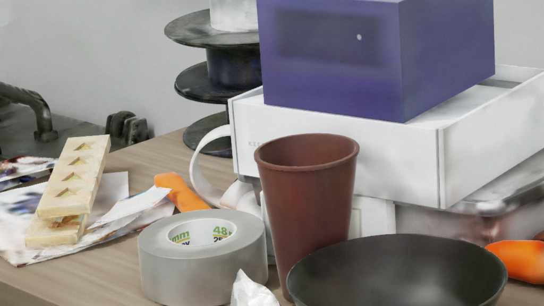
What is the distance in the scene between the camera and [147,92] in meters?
2.166

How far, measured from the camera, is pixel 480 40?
1307mm

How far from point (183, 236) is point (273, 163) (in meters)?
0.126

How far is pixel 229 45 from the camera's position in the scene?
5.096 feet

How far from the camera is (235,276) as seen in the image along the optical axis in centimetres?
122.5

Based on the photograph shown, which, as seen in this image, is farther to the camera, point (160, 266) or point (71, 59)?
point (71, 59)

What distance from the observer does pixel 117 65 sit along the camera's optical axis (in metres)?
2.204

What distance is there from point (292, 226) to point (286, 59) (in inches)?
6.66

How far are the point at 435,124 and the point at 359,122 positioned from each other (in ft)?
0.227

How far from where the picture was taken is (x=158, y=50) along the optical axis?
6.946 feet

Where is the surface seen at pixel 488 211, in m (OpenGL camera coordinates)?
(0.188, -0.051, -1.223)

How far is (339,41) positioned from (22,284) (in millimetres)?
372

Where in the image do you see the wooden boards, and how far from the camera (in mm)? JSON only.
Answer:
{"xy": [68, 217], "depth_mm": 1416}

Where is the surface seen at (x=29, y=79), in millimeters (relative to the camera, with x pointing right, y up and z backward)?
(-413, 124, -2398)

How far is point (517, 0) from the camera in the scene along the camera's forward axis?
1.609 m

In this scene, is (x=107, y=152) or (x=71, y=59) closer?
(x=107, y=152)

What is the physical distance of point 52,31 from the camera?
90.88 inches

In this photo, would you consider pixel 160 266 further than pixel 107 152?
No
